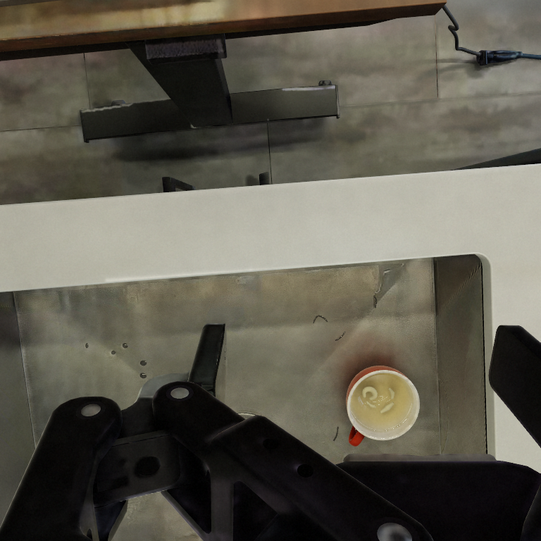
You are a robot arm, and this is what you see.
Question: how far up or down should you move the gripper, in its own frame, to line up on the spot at pixel column 253, row 7? No need to be exact.
Answer: Up 16 centimeters

Question: What is the two-direction offset between the gripper axis and the spot at pixel column 179, row 26? No need to be exact.
Answer: Left 11 centimeters, then up 15 centimeters

Question: Measured only along the gripper's pointing direction, how far away from the fingertips is the spot at pixel column 172, row 27? No need to be exact.
Answer: 40 centimeters

Question: The spot at pixel column 172, row 27 is the target. How far do I shift sideways and vertically to align? No need to be exact.
Answer: Left 12 centimeters, then up 15 centimeters

Question: Estimate the left/right move needed to align the gripper with the spot at pixel column 253, row 7. No need to be exact.
Answer: Left 4 centimeters

